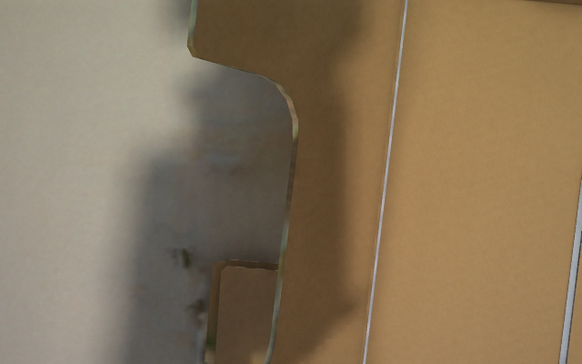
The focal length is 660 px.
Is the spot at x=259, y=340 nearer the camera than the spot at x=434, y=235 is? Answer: no
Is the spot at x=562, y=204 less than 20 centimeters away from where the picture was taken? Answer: no
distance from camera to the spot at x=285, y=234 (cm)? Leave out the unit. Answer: 26.2
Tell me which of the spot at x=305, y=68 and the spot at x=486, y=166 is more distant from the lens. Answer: spot at x=486, y=166
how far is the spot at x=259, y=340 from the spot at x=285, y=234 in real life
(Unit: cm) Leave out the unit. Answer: 12.3
